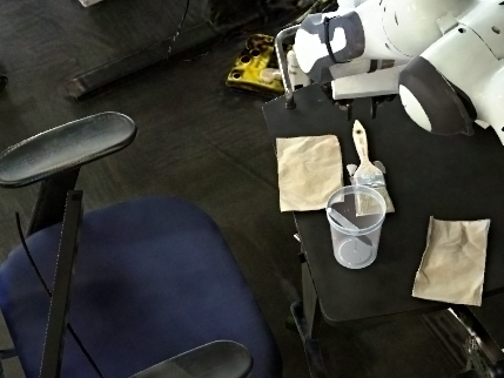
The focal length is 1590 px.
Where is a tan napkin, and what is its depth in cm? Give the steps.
Pixel: (442, 265)
Edges: (422, 256), (485, 263)
Size in the image = √((485 - 422)² + (263 - 256)²) = 63 px
Actual size ≈ 9.7 cm
Distance from the camera = focal length · actual size / size in the image = 1590 · 9.7 / 63 = 244.8 cm
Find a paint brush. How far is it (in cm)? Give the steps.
Pixel: (365, 177)
Edges: (350, 179), (380, 162)
Size in the image = √((380 - 350)² + (179 - 162)²) = 34 px
Actual size ≈ 6.0 cm
Distance from the camera = focal length · actual size / size in the image = 1590 · 6.0 / 34 = 280.6 cm
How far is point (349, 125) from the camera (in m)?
2.712
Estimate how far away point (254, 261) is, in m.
3.465
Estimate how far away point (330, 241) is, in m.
2.562
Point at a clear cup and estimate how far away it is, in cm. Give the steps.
Pixel: (348, 198)
Edges: (356, 185), (356, 268)
Size in the image = 268 - 185 = 83 px
Actual size ≈ 13.2 cm
Distance from the camera = focal length · actual size / size in the image = 1590 · 13.2 / 83 = 252.9 cm
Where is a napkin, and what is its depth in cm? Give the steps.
Pixel: (310, 187)
Edges: (278, 175), (341, 171)
Size in the image = √((341 - 278)² + (175 - 171)²) = 63 px
Actual size ≈ 10.5 cm
Distance from the camera = focal length · actual size / size in the image = 1590 · 10.5 / 63 = 265.0 cm
